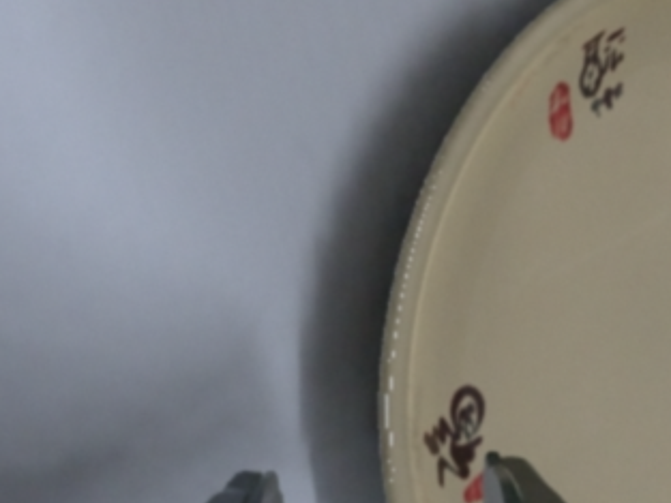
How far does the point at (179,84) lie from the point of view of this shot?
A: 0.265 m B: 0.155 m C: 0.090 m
B
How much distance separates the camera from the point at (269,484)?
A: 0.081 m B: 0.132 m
B
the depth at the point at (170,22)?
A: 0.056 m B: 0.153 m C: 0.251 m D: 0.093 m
B
